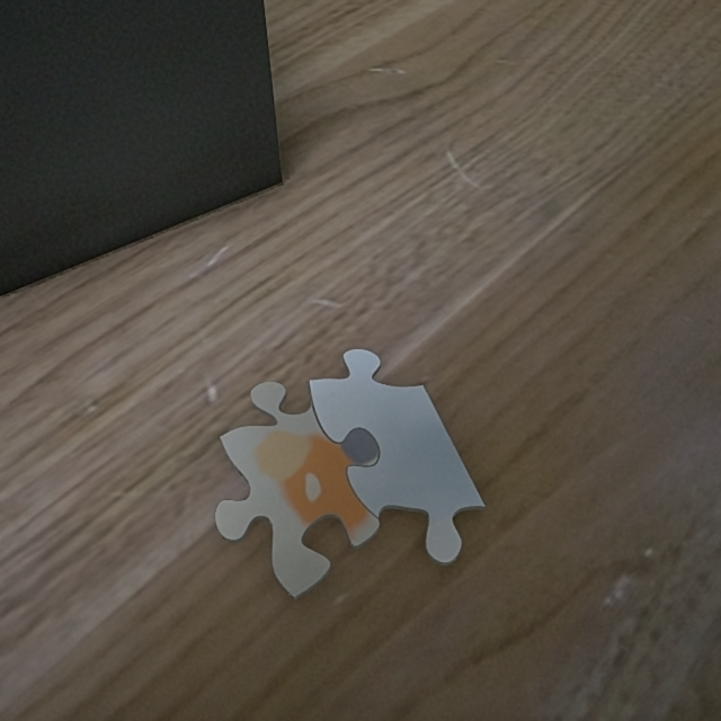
> What's the front-to-back distance from the surface at (167, 23) to the surface at (658, 52), relative to the camera? Tell me briefly.
Around 10.2 centimeters deeper.
> Which sits further from the lens, the surface at (73, 314) or the surface at (670, 107)? Tell me briefly.
It's the surface at (670, 107).
> Depth to the surface at (468, 272), please. Tell me briefly.
Somewhere near 19.4 centimeters.
> The surface at (126, 38) is less than 29 centimeters from camera, true?
Yep.
